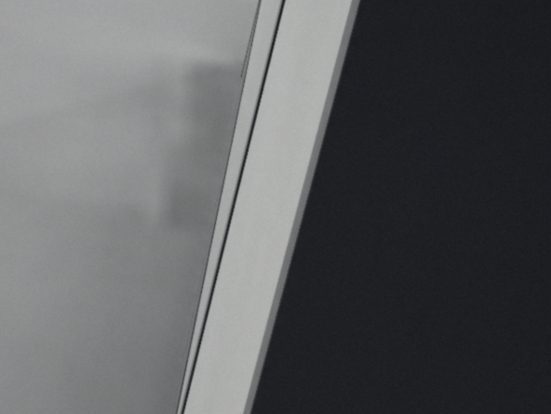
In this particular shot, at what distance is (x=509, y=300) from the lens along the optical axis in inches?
14.67

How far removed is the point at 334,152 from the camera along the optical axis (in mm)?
362

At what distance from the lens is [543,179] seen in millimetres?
360

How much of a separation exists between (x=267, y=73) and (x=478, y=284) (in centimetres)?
41.4

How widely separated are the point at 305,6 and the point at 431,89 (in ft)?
0.748

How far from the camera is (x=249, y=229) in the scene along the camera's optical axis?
61.3 cm

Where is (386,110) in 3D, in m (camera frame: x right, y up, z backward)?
(0.015, 0.013, -0.357)

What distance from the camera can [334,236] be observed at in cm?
37.0

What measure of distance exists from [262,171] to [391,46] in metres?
0.273

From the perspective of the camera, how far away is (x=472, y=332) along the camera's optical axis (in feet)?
1.236

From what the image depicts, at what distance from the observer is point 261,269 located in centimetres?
49.3

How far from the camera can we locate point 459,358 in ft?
1.245

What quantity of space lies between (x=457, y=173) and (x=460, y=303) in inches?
0.86

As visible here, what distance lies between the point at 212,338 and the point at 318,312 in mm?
345

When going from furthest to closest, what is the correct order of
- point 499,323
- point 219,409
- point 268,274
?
point 219,409 → point 268,274 → point 499,323

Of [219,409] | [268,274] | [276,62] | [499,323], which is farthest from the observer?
[276,62]

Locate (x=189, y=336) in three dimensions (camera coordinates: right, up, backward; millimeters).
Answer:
(-34, -50, -1053)

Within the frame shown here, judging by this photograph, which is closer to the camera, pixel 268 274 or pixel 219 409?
pixel 268 274

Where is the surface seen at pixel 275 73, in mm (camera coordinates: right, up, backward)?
(0, 34, -693)

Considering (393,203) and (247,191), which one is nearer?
(393,203)

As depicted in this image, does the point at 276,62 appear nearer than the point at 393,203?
No

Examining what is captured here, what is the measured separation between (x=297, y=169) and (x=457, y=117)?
0.084m

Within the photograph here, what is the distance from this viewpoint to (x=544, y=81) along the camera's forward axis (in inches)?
13.84
